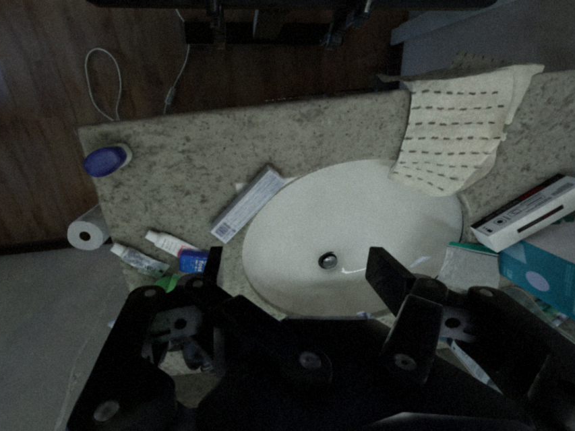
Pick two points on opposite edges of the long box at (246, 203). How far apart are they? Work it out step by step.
Real size ≈ 14.5 cm
Edge pixels: (215, 236), (277, 172)
Apparent size = √((277 − 215)² + (236 − 172)²) = 89 px
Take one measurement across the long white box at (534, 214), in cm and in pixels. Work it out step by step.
Real size ≈ 6.2 cm
Edge pixels: (523, 194), (542, 228)
Apparent size = √((542 − 523)² + (228 − 194)²) = 39 px
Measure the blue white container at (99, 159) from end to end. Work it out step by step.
Real size ≈ 6.6 cm
Edge pixels: (85, 170), (129, 148)
Apparent size = √((129 − 85)² + (170 − 148)²) = 49 px
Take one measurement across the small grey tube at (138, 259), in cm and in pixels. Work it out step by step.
Real size ≈ 8.4 cm
Edge pixels: (122, 252), (165, 272)
Apparent size = √((165 − 122)² + (272 − 252)²) = 47 px
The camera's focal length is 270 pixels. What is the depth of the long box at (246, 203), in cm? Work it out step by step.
Distance from the camera = focal length × real size / apparent size = 270 × 14.5 / 89 = 44.0 cm
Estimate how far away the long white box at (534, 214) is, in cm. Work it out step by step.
Distance from the camera = focal length × real size / apparent size = 270 × 6.2 / 39 = 42.9 cm
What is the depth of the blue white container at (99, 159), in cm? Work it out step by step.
Distance from the camera = focal length × real size / apparent size = 270 × 6.6 / 49 = 36.4 cm
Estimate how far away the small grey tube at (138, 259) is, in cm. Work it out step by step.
Distance from the camera = focal length × real size / apparent size = 270 × 8.4 / 47 = 48.3 cm
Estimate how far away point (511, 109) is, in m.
0.406
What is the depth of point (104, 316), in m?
0.850
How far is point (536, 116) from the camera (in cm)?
41.4
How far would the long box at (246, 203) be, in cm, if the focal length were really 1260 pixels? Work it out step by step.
Distance from the camera = focal length × real size / apparent size = 1260 × 14.5 / 89 = 205.3 cm
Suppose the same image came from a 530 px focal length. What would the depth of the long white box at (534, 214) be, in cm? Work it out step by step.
Distance from the camera = focal length × real size / apparent size = 530 × 6.2 / 39 = 84.3 cm
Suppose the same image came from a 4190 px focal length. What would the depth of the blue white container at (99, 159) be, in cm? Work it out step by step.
Distance from the camera = focal length × real size / apparent size = 4190 × 6.6 / 49 = 564.4 cm
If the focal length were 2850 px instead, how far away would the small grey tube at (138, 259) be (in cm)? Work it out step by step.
Distance from the camera = focal length × real size / apparent size = 2850 × 8.4 / 47 = 509.4 cm
